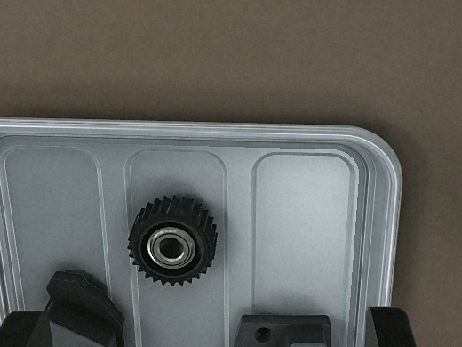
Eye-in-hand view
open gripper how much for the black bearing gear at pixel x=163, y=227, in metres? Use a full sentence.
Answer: The black bearing gear at pixel x=163, y=227 has a width of 0.029 metres.
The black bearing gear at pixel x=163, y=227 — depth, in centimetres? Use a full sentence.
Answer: The estimated depth of the black bearing gear at pixel x=163, y=227 from the camera is 23.7 centimetres.
